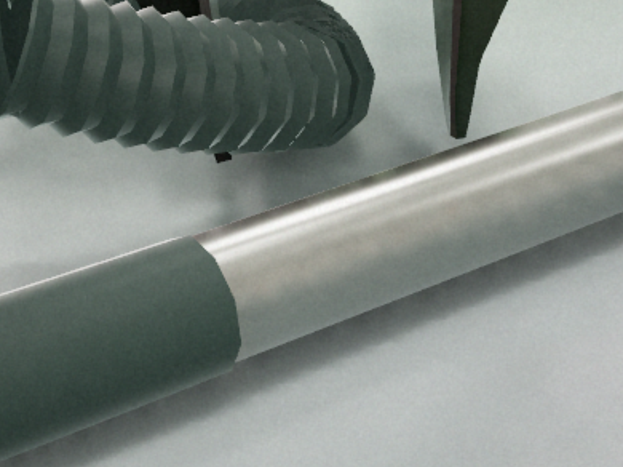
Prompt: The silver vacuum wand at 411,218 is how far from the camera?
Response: 0.401 m.

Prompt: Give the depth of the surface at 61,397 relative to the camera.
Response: 0.353 m.

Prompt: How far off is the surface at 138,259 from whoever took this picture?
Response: 0.373 m.

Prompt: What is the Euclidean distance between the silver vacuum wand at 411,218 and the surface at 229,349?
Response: 0.058 m.

